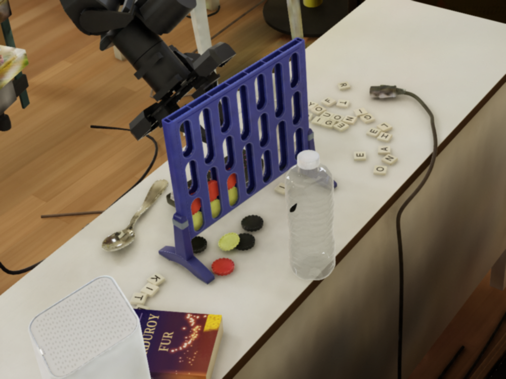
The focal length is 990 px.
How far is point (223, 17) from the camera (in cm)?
326.1
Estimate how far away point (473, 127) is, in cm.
169.6
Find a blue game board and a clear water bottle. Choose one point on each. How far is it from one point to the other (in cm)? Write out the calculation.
Blue game board: pixel (279, 63), depth ≈ 136.0 cm
Clear water bottle: pixel (316, 261), depth ≈ 132.2 cm
Offset across the image ≈ 27.3 cm
Depth offset = 136.0 − 132.2 = 3.8 cm
Total distance = √(offset across the image² + depth offset²) = √(27.3² + 3.8²) = 27.6 cm
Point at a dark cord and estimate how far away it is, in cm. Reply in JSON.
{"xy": [387, 93], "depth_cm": 167.9}
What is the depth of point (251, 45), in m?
3.10
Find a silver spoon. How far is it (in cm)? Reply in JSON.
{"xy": [157, 187], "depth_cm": 153.7}
